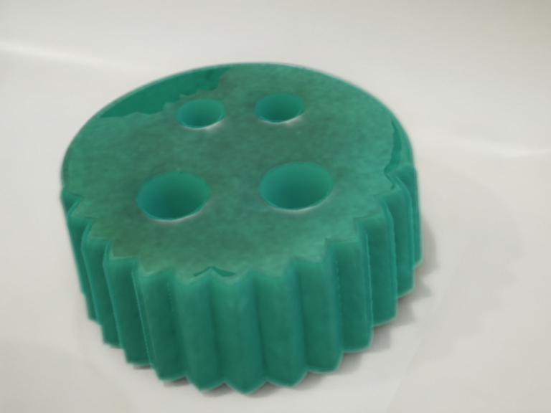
> Could you estimate how far the green sponge at (255, 270) is from the camera?
[a] 0.390 m
[b] 0.575 m
[a]
> Is the point at (232, 125) less than 0.3 m away from where the picture was taken?
[a] Yes
[b] No
[b]
> Checking: how far is the point at (288, 71) from my camera right now?
[a] 0.455 m
[b] 0.867 m
[a]
> What's the distance to the point at (120, 178) from the camera position?
[a] 0.300 m
[b] 0.423 m
[b]
> Estimate how far from the lens the point at (102, 213) is.
[a] 0.906 m
[b] 0.611 m
[c] 0.412 m
[d] 0.278 m
[c]
